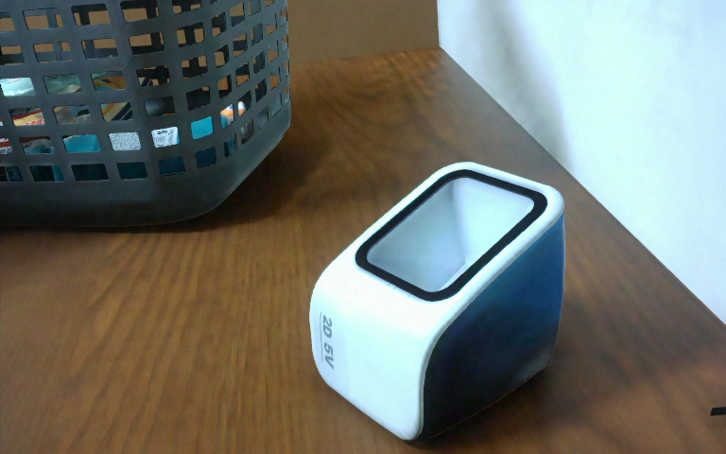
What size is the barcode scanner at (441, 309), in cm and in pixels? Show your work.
Physical span ≈ 13.8 cm
Opposite edges: (341, 394), (563, 209)
Span in the image = √((563 - 341)² + (394 - 209)²) = 289 px
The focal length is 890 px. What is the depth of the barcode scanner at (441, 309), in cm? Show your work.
Distance from the camera = focal length · physical span / span in the image = 890 · 13.8 / 289 = 42.5 cm
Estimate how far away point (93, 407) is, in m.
0.46
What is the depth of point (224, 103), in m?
0.64
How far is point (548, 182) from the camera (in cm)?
67.3
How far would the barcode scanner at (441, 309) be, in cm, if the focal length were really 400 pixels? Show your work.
Distance from the camera = focal length · physical span / span in the image = 400 · 13.8 / 289 = 19.1 cm
